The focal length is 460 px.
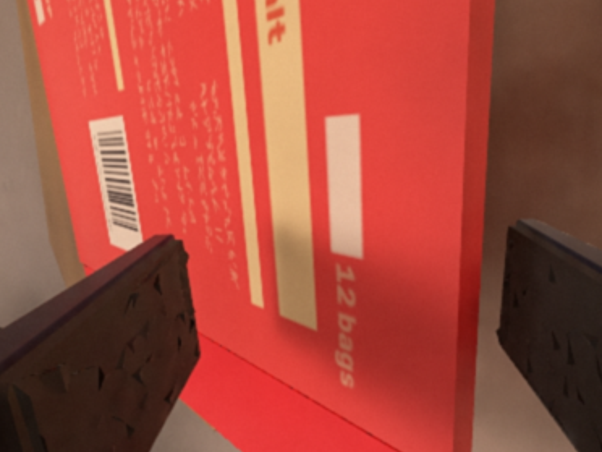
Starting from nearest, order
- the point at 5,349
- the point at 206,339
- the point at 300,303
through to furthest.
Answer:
the point at 5,349, the point at 300,303, the point at 206,339

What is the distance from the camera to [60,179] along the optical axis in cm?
28.8

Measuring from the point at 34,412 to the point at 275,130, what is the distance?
66 mm

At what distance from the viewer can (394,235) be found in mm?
74

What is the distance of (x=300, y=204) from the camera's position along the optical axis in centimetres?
9.3

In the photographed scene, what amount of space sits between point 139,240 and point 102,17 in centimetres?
7.2

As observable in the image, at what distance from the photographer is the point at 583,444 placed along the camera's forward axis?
2.21 inches

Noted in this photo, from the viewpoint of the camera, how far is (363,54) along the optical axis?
74 mm

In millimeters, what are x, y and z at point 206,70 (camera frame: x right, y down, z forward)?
(-21, -35, 113)

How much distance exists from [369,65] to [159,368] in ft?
0.190

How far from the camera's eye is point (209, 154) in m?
0.119

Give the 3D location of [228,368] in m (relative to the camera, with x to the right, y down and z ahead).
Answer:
(-0.020, 0.042, 0.133)

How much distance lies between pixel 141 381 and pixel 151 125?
0.313ft

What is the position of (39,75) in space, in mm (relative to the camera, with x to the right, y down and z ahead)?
(-142, -81, 277)

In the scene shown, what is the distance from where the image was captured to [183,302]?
87mm

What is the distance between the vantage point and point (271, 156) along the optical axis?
3.87 inches

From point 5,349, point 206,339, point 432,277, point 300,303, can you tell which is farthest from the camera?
point 206,339

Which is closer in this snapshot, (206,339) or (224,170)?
(224,170)

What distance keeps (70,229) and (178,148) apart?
0.195 metres

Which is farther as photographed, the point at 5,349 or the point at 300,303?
the point at 300,303

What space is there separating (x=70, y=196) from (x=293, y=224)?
17.9 cm

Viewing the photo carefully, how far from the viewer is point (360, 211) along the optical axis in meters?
0.080
